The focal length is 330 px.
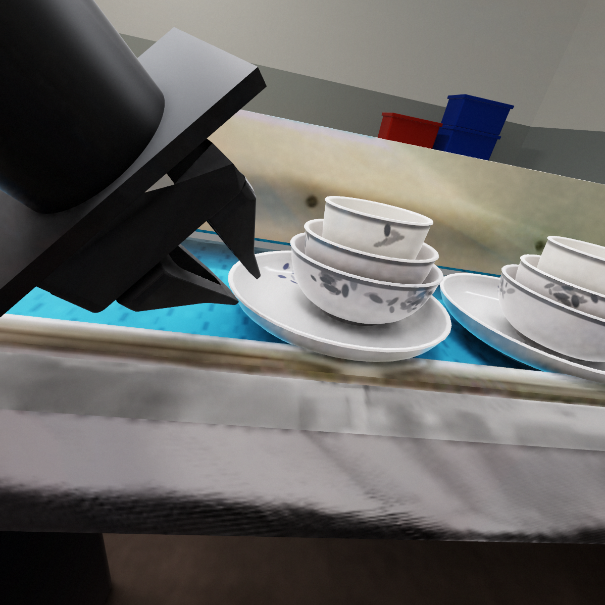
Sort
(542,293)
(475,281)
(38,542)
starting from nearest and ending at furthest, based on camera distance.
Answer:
(542,293)
(475,281)
(38,542)

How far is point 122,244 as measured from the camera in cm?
10.5

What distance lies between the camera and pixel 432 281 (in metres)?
0.234

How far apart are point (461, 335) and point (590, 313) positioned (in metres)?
0.083

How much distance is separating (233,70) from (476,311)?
10.87 inches

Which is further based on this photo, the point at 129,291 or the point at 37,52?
the point at 129,291

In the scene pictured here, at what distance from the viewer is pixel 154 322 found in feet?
0.701

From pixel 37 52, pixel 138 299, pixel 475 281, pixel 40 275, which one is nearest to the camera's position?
pixel 37 52

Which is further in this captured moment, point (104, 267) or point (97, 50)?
point (104, 267)

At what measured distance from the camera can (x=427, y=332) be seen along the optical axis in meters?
0.227

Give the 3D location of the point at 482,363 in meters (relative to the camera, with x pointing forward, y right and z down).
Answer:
(0.243, 0.130, 0.044)

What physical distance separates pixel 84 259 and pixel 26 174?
2.6 cm

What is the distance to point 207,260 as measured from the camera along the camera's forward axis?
0.307 m

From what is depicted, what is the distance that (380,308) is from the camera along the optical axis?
201mm

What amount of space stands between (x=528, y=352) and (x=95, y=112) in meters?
0.246

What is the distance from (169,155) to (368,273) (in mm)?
130

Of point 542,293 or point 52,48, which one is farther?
point 542,293

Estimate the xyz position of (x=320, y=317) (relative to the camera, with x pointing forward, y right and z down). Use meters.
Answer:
(0.233, 0.013, 0.011)

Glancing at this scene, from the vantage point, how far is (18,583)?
1.437ft

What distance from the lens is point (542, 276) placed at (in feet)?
0.763

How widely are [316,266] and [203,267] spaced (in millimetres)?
66

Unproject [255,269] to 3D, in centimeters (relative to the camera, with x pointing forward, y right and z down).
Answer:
(17.7, -2.5, -1.7)

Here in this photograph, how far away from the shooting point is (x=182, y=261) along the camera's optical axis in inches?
6.69
